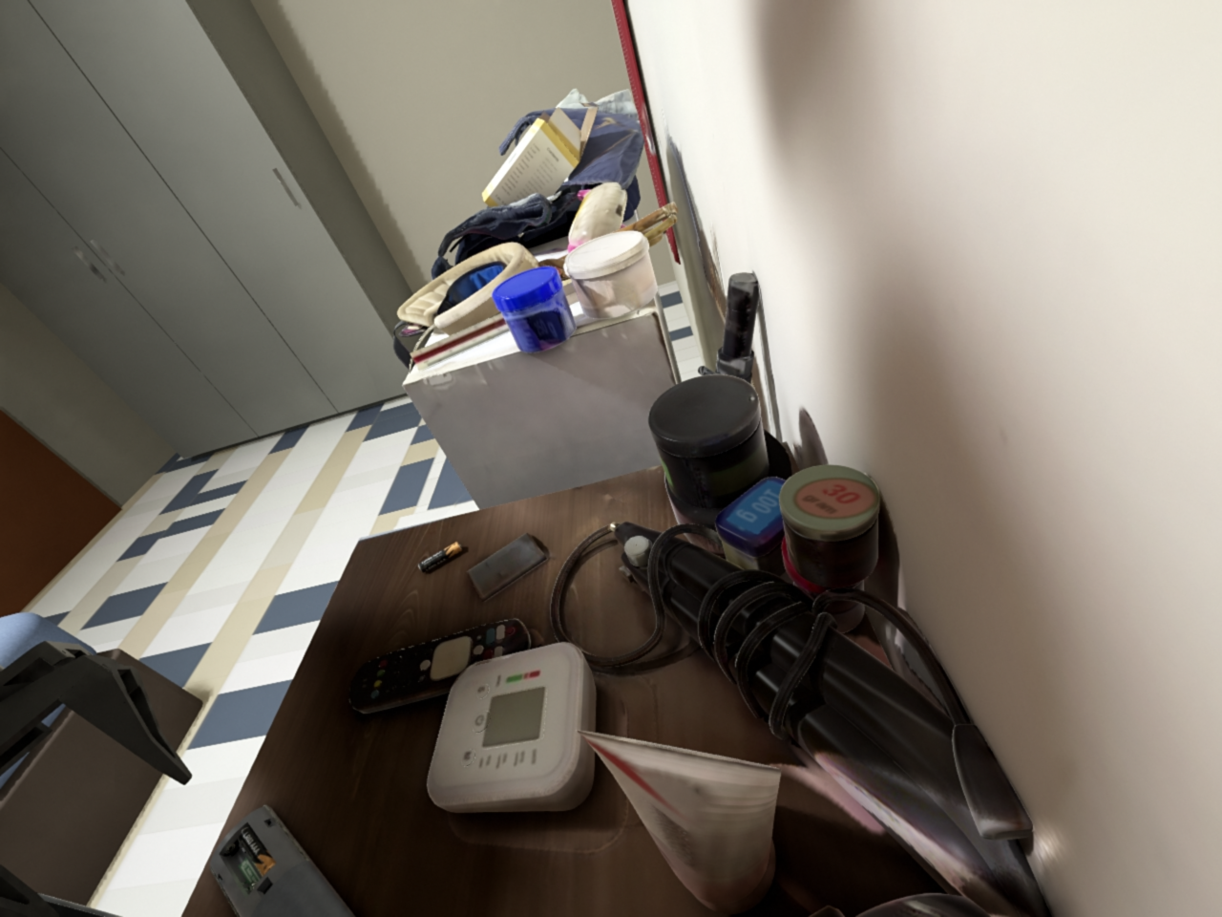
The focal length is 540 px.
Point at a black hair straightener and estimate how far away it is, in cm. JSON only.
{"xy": [740, 615], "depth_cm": 34.1}
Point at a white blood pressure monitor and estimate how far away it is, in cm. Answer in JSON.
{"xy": [551, 768], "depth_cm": 30.9}
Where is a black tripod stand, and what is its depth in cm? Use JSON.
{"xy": [738, 290], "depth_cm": 49.3}
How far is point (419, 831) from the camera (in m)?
0.348
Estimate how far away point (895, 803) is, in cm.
25.2
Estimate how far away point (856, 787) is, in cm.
26.9
